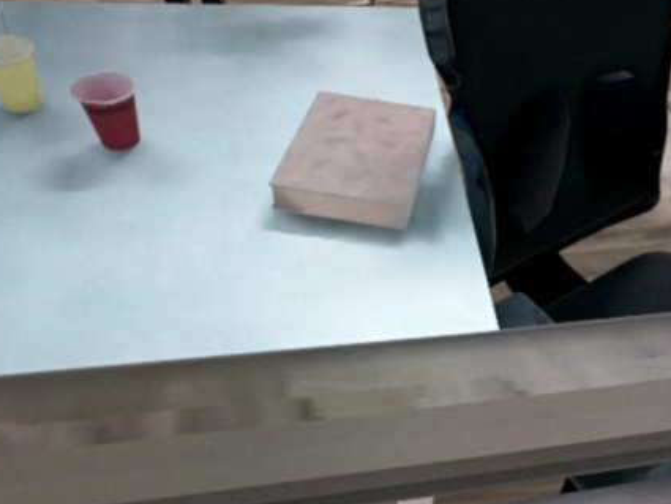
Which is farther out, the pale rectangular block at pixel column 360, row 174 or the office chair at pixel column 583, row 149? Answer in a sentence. That's the office chair.
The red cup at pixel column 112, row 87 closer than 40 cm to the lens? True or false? False
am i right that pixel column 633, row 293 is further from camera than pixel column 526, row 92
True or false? True
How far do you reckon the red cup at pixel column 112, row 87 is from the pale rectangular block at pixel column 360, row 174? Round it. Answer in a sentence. My estimate is 35 cm.
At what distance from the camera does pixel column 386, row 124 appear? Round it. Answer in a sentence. It's 96 cm away.
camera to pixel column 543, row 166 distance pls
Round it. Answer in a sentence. Pixel column 543, row 166 sits about 102 cm away.
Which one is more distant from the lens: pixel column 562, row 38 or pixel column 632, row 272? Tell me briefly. pixel column 632, row 272
